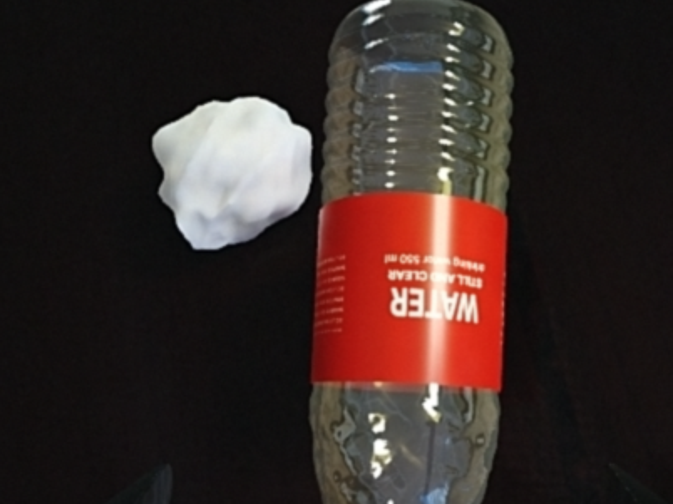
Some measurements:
To fit around the crumpled white paper, the fingers should spread 6 centimetres.
The Euclidean distance from the clear plastic bottle seen at (424, 357) to the crumpled white paper seen at (260, 149) measures 11 centimetres.
